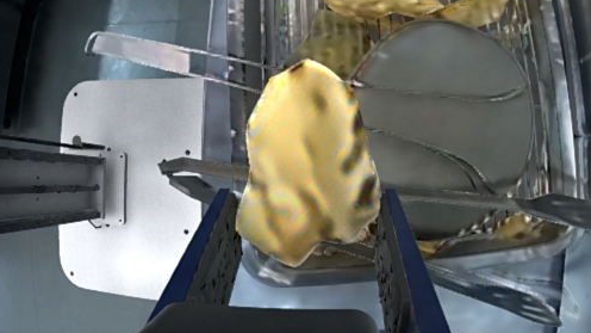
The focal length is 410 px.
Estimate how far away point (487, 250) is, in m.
0.304
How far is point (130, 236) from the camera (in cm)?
85.8
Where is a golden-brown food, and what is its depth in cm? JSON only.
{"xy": [330, 185], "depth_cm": 12.3}
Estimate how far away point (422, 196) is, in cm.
25.7
